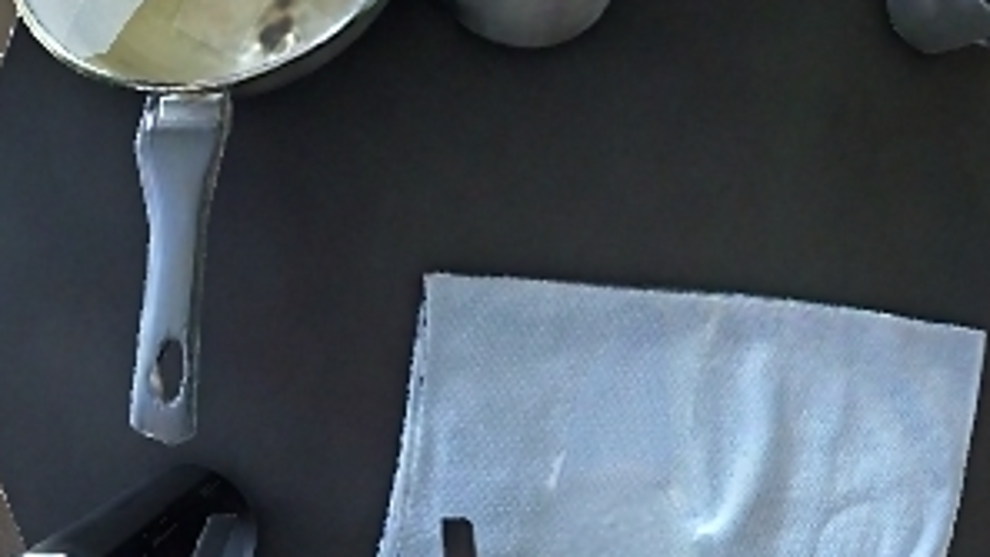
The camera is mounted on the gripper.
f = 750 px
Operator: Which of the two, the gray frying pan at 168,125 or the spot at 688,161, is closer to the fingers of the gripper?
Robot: The gray frying pan at 168,125
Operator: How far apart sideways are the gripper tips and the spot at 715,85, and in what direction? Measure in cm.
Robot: Right: 22.2 cm
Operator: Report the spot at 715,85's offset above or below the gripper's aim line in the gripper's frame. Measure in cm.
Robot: Up: 10.2 cm
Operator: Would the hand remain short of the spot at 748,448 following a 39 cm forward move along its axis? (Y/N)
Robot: N
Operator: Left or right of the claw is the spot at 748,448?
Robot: Right
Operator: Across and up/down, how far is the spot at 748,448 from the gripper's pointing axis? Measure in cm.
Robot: Right: 23.2 cm / down: 12.4 cm
